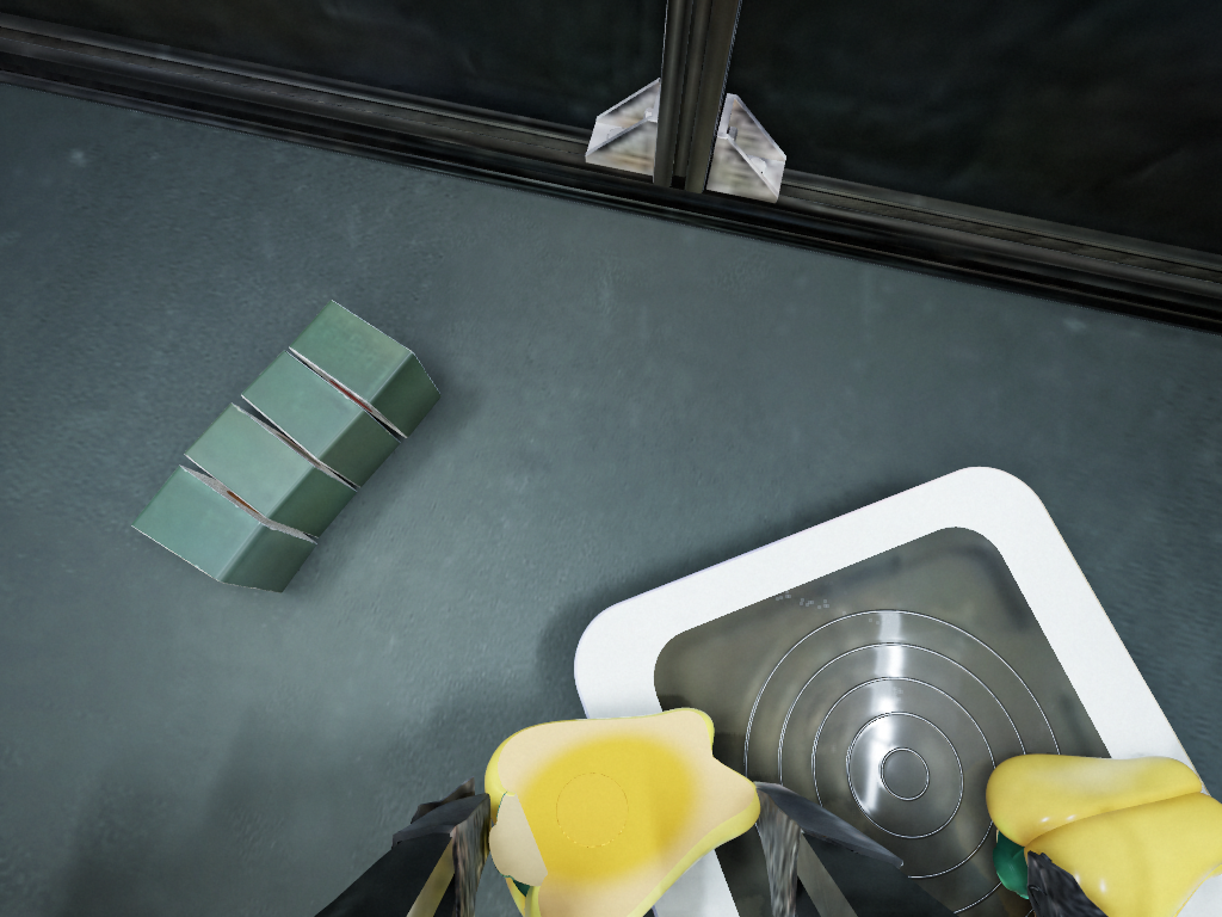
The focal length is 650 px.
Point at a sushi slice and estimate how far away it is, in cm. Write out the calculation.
Location: (248, 466)
Endpoints: (209, 426), (332, 520)
Apparent size = sqrt((332 - 209)^2 + (520 - 426)^2) = 155 px
Real size: about 5.0 cm
Distance from the camera = focal length * real size / apparent size = 650 * 5.0 / 155 = 21.0 cm
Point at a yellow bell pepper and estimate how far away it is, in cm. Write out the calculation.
Location: (654, 789)
Endpoints: (490, 829), (758, 802)
Apparent size = sqrt((758 - 490)^2 + (829 - 802)^2) = 269 px
Real size: about 5.9 cm
Distance from the camera = focal length * real size / apparent size = 650 * 5.9 / 269 = 14.3 cm
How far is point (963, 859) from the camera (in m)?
0.175
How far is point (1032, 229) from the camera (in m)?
0.246
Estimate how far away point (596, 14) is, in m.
0.216
